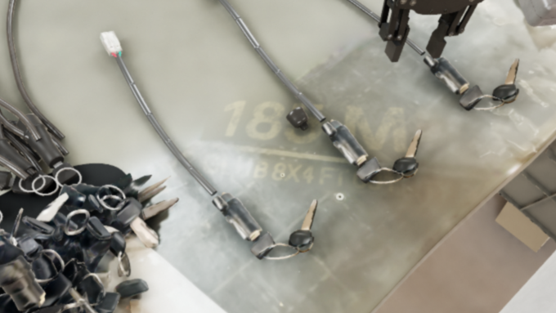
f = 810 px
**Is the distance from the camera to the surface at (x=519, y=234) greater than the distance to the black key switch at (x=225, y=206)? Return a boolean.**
true

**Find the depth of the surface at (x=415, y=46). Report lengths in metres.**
around 0.836 m

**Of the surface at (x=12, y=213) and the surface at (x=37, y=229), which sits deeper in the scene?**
the surface at (x=12, y=213)

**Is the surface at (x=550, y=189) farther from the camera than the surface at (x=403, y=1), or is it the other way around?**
the surface at (x=550, y=189)

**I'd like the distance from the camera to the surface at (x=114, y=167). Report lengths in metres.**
around 0.767 m

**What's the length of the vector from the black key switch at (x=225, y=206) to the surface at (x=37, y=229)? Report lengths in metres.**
around 0.170 m

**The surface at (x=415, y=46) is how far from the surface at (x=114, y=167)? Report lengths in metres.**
around 0.328 m

